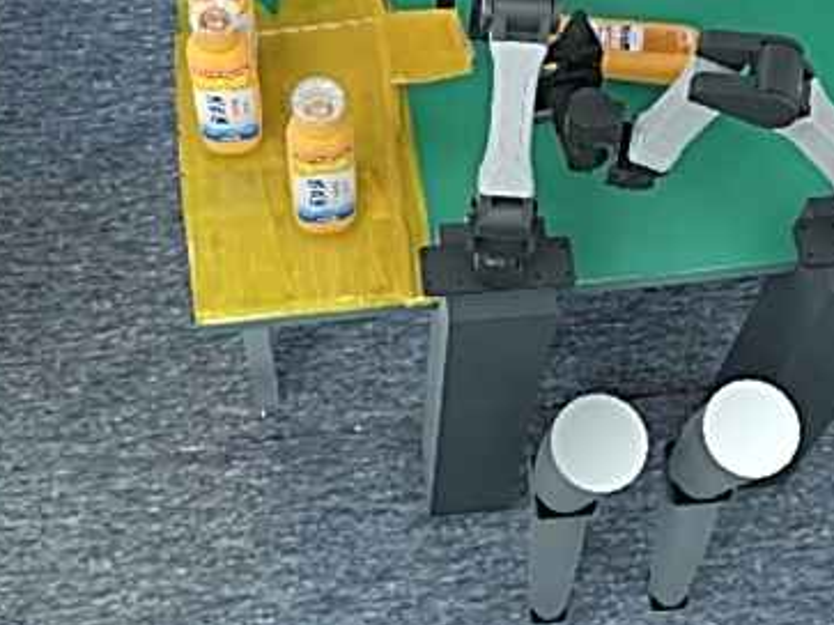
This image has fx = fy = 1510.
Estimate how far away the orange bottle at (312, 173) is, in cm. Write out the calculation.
Physical size ≈ 8.4 cm
Endpoints: (289, 175), (355, 171)
Size in the image = √((355 − 289)² + (175 − 171)²) = 66 px
Distance from the camera = focal length × physical size / size in the image = 1510 × 8.4 / 66 = 192.2 cm
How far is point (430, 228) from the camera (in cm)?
207.4
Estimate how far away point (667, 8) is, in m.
2.277
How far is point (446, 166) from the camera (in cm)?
212.3
